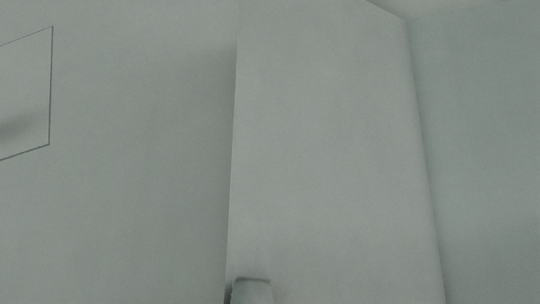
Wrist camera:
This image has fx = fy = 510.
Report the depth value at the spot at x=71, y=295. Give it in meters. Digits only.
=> 0.186
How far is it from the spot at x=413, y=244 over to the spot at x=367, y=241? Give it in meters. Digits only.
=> 0.018
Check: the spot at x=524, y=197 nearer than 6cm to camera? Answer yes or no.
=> no
